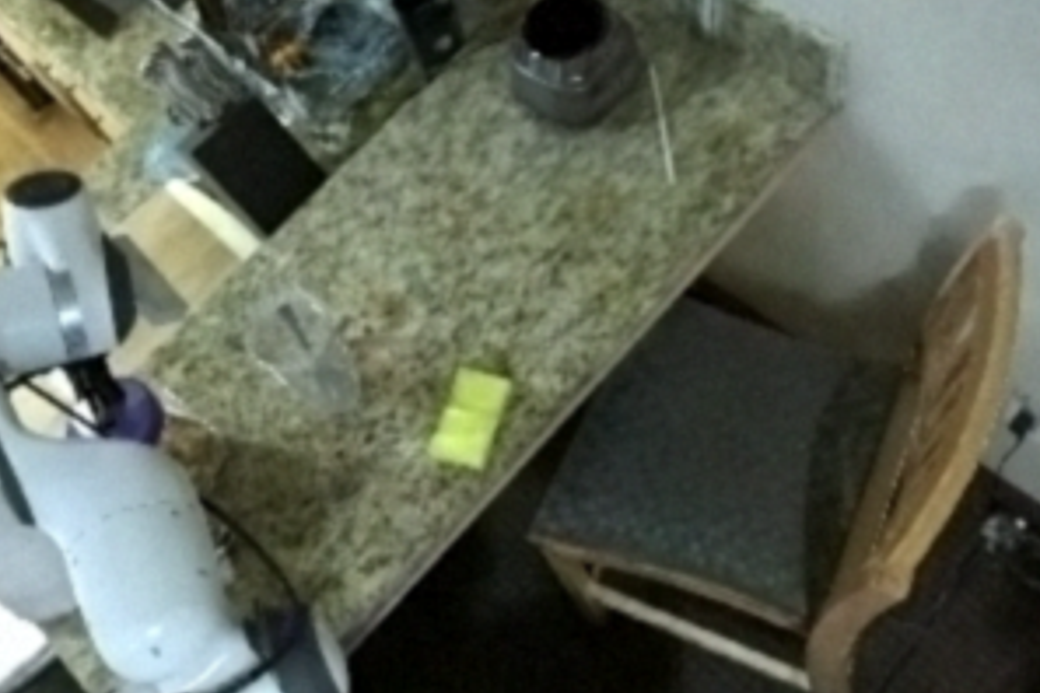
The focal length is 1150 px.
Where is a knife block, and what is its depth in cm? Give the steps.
Location: (243, 176)
Endpoints: (216, 195), (290, 130)
Apparent size = √((290 − 216)² + (195 − 130)²) = 98 px
Actual size ≈ 14.2 cm
Distance from the camera = focal length × actual size ÷ apparent size = 1150 × 14.2 ÷ 98 = 166.6 cm
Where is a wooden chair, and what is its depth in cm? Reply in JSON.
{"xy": [754, 512], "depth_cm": 161.6}
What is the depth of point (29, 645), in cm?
177.1
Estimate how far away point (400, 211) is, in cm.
160.0
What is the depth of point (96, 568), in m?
0.855
